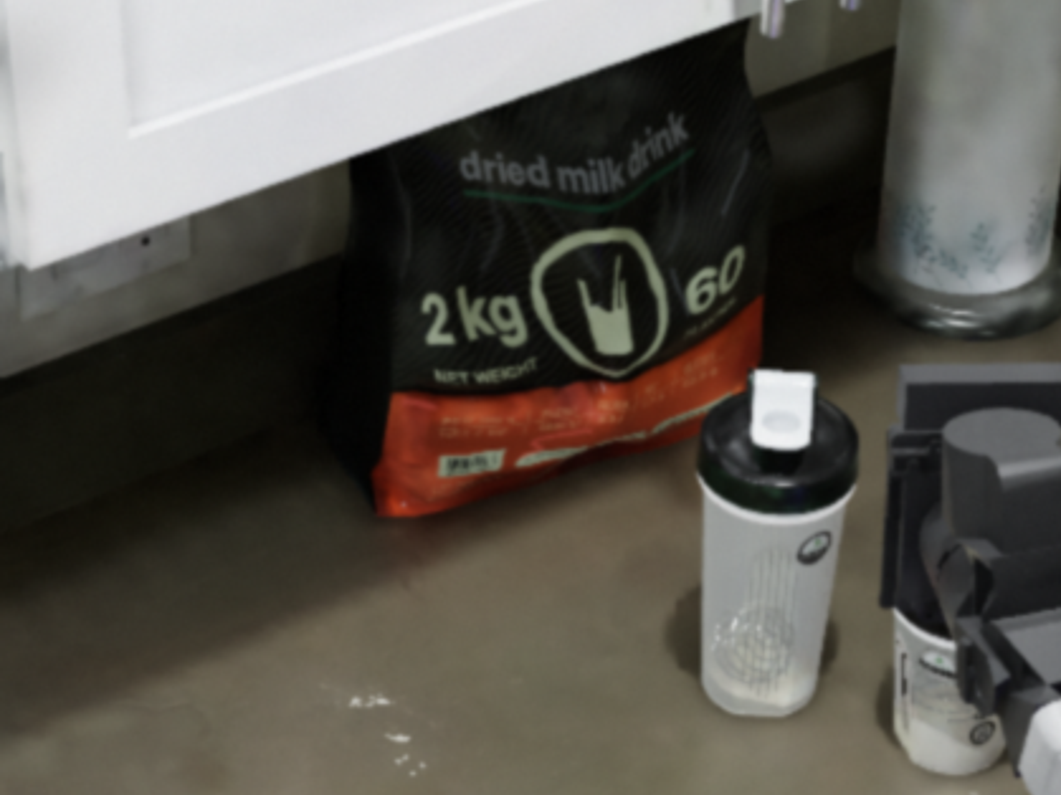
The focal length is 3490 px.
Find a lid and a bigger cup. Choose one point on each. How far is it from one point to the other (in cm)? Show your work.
Lid: at (803, 449), depth ≈ 199.9 cm
Bigger cup: at (778, 591), depth ≈ 206.2 cm
Difference across the image ≈ 8.4 cm
Depth difference = 206.2 − 199.9 = 6.3 cm
Distance = √(difference across the image² + depth difference²) = √(8.4² + 6.3²) = 10.5 cm
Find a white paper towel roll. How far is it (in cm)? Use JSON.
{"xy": [943, 231], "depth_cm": 241.1}
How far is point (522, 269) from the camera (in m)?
2.18
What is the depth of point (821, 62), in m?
2.49
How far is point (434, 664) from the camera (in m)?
2.14
